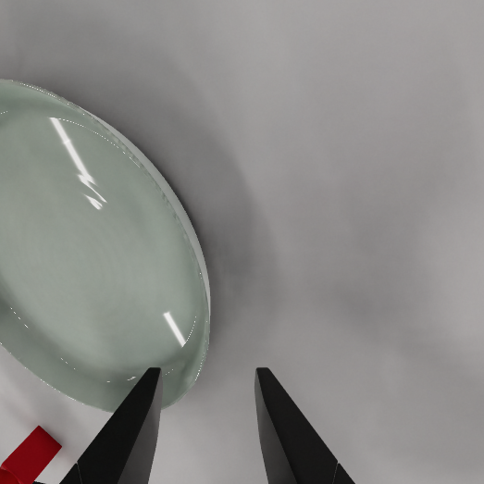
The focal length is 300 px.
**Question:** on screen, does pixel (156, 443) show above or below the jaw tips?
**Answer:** below

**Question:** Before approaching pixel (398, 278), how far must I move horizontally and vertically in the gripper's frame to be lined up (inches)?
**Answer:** 2.7 inches to the right; 1.1 inches up

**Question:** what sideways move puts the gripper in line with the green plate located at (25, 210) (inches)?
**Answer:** 4.1 inches to the left

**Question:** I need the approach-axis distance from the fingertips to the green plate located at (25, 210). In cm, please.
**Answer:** 8.6 centimetres

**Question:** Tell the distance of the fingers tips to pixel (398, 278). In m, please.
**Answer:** 0.076 metres

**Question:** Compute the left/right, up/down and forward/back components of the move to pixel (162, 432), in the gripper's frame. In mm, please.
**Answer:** 33 millimetres to the left; 123 millimetres down; 63 millimetres forward

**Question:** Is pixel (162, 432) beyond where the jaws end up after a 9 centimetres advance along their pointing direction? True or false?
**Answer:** false

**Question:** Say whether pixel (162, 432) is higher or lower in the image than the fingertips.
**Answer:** lower

